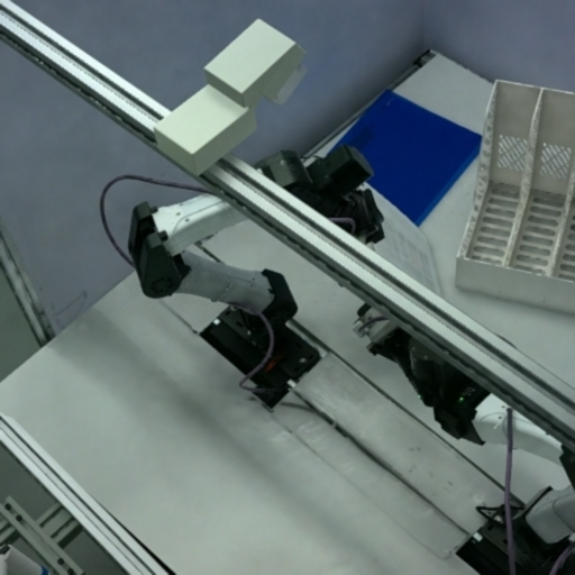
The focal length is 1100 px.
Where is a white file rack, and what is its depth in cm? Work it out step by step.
Position in the image: (541, 118)
Edge pixels: (512, 300), (549, 88)
Size in pixels = sqrt((549 - 512)^2 + (300 - 88)^2) = 215 px
Actual size: about 38.1 cm
Depth = focal length * actual size / size in pixels = 1100 * 38.1 / 215 = 194.9 cm
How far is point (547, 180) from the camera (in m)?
2.10
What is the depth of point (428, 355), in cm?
151.6
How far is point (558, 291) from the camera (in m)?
1.94
